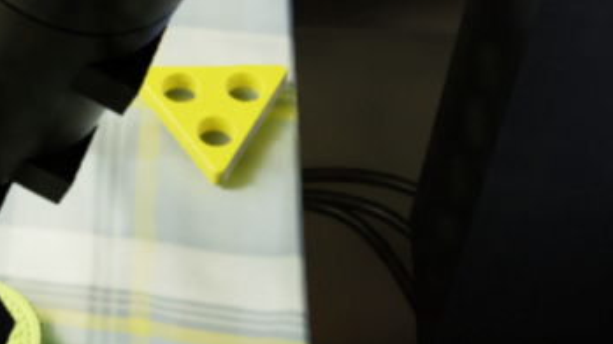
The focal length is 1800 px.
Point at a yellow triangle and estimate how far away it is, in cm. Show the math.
Pixel: (197, 121)
Endpoints: (155, 66), (256, 130)
Size in pixels = sqrt((256 - 155)**2 + (130 - 66)**2) = 120 px
True size ~ 4.2 cm
Depth = focal length * true size / size in pixels = 1800 * 4.2 / 120 = 63.0 cm
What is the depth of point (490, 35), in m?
1.007
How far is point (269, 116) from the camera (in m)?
0.614
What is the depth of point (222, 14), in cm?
64.2
